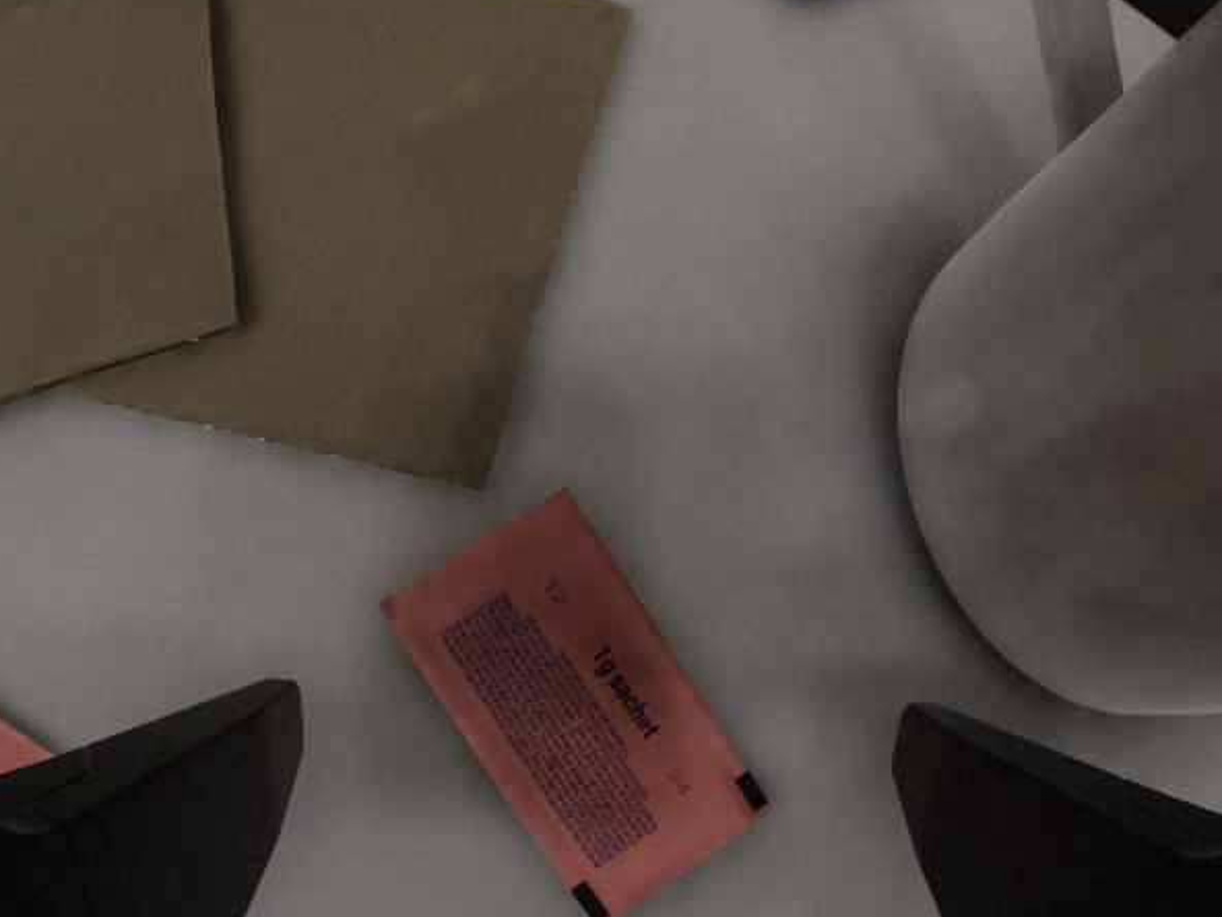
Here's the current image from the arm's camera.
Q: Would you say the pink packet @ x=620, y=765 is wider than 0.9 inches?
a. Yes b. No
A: a
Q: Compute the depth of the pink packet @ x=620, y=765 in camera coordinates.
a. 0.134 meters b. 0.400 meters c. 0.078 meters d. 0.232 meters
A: a
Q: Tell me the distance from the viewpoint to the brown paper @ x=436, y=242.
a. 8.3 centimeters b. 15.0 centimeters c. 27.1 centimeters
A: b
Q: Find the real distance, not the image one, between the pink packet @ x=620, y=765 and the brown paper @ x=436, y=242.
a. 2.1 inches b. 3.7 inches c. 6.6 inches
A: b
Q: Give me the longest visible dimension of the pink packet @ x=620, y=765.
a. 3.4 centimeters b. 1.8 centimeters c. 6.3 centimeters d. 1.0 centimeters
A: c
